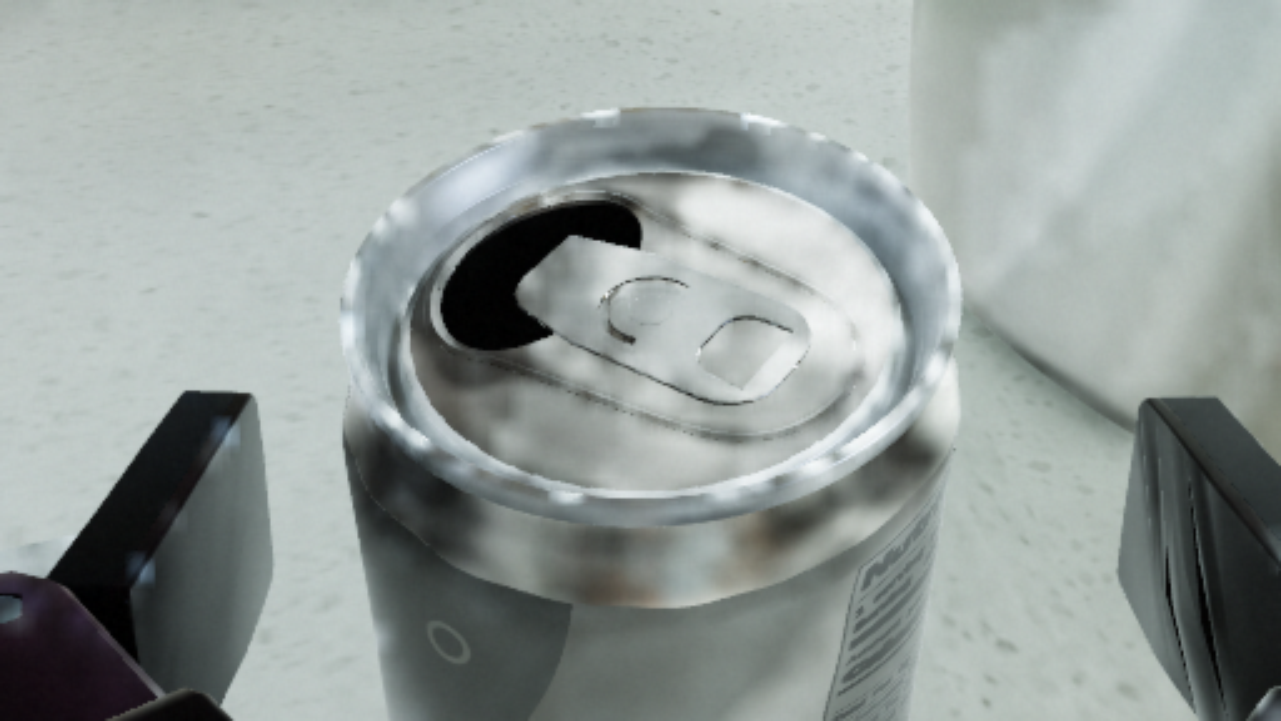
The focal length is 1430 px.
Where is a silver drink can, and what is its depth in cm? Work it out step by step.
Location: (596, 454)
Edge pixels: (342, 414), (960, 414)
Size in pixels = 960 - 342 = 618 px
True size ≈ 5.4 cm
Distance from the camera = focal length · true size / size in pixels = 1430 · 5.4 / 618 = 12.5 cm
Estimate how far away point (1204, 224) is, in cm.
27.0
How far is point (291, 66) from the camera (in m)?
0.43
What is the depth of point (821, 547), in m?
0.12
